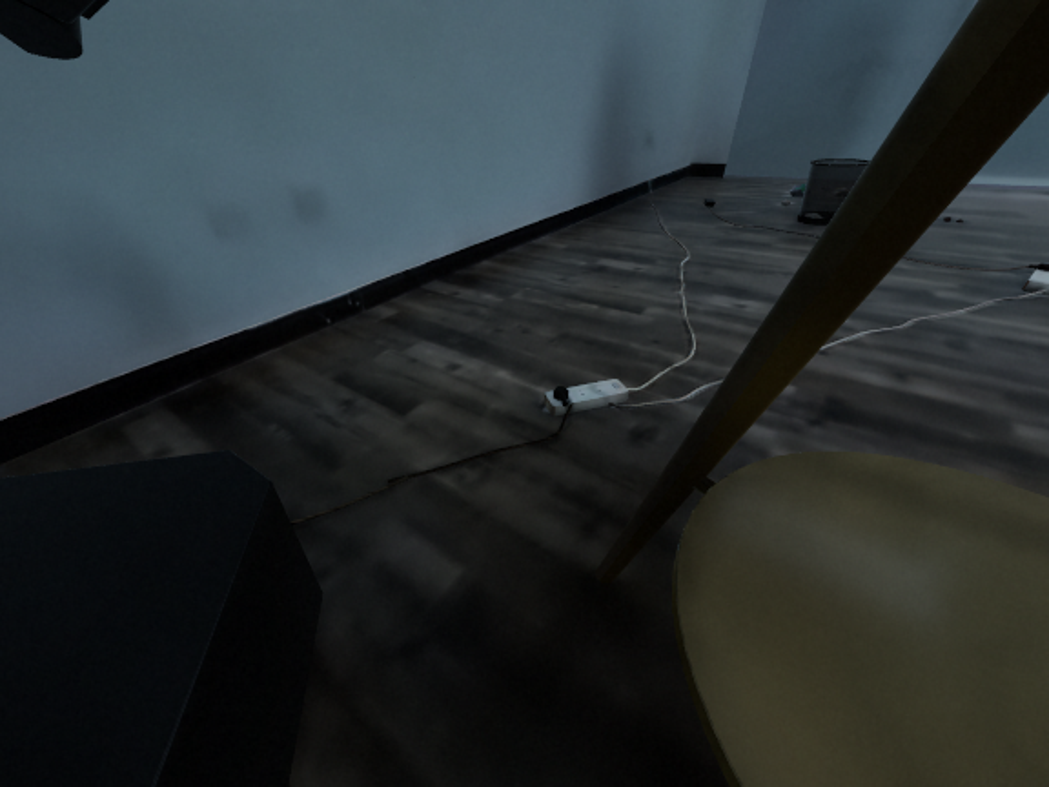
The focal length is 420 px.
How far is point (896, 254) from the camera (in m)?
0.216
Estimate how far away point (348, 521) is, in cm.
69.3
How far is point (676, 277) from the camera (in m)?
1.577
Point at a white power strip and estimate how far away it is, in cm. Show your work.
Location: (589, 398)
Edges: (544, 404), (626, 389)
Size in the image = sqrt((626 - 544)^2 + (404 - 389)^2) = 83 px
Real size: about 18.6 cm
Distance from the camera = focal length * real size / size in the image = 420 * 18.6 / 83 = 94.1 cm
